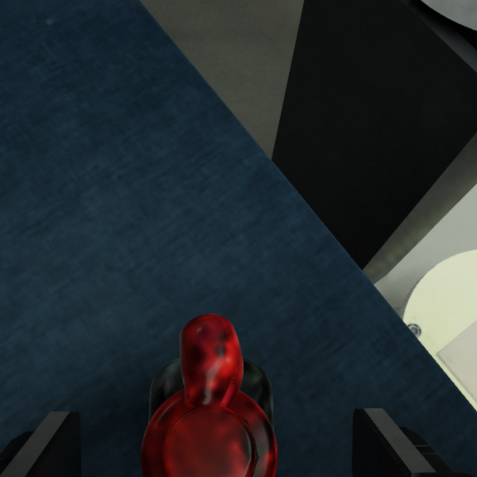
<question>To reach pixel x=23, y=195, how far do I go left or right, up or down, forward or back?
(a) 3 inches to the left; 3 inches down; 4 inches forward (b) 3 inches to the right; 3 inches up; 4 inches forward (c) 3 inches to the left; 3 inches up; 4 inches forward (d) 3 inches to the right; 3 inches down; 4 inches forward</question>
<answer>c</answer>
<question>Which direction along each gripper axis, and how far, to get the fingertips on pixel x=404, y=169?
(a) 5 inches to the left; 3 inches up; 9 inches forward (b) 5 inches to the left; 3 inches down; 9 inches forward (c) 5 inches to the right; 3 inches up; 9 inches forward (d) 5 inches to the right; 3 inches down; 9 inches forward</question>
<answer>c</answer>
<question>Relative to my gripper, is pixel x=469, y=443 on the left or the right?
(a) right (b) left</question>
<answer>a</answer>
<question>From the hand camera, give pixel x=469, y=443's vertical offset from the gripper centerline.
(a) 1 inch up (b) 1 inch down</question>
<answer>b</answer>
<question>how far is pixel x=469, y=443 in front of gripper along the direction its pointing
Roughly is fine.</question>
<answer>2 inches</answer>
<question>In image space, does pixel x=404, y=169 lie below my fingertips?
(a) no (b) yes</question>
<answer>a</answer>
